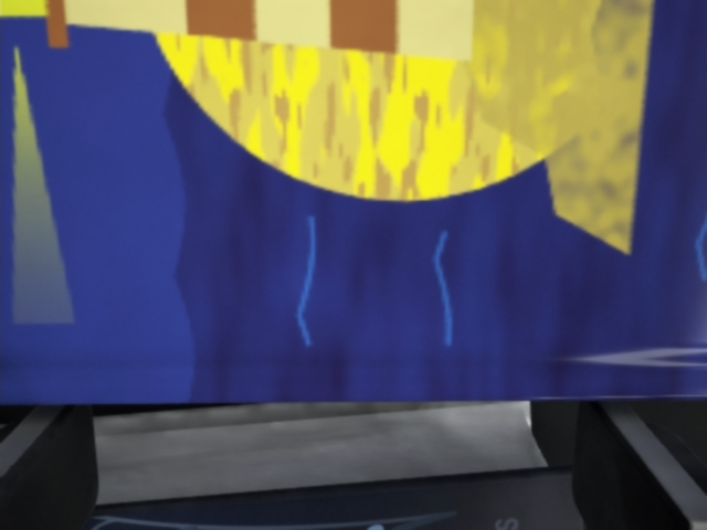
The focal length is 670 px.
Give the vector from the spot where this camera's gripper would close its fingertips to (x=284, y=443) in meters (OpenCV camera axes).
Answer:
(-0.015, 0.018, 0.042)

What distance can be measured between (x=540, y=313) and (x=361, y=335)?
0.027m

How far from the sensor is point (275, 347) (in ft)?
0.331

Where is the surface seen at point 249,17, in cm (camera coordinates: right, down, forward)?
(-1.4, -3.3, 9.0)

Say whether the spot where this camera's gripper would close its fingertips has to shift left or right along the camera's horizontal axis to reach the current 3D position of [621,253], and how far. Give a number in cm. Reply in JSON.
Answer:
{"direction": "right", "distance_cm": 4.2}

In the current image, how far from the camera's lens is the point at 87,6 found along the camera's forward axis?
0.089 metres

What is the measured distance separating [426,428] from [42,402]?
10.1 cm

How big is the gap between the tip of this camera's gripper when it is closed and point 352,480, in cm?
3.4

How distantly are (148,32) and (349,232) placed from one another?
38 millimetres

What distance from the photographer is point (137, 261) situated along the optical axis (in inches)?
3.83

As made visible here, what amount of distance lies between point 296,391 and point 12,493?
0.134 feet

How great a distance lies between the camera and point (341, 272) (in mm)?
98

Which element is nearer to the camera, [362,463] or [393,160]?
[393,160]

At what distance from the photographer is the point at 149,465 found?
17.1 centimetres

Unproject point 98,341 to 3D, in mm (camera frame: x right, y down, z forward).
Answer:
(-38, 11, 100)

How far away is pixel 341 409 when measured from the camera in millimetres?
181

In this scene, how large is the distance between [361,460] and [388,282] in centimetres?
8.1

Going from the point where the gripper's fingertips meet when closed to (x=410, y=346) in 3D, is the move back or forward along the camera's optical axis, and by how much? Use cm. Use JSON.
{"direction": "back", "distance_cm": 3.1}

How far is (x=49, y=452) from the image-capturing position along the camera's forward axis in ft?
0.331

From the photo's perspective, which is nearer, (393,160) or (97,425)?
(393,160)

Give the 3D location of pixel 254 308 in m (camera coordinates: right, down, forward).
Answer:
(-0.015, 0.006, 0.099)

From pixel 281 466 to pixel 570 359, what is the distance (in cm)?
8.9

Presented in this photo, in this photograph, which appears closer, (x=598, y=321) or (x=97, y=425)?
(x=598, y=321)

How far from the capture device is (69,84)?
0.300 ft

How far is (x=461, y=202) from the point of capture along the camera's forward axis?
3.78 inches
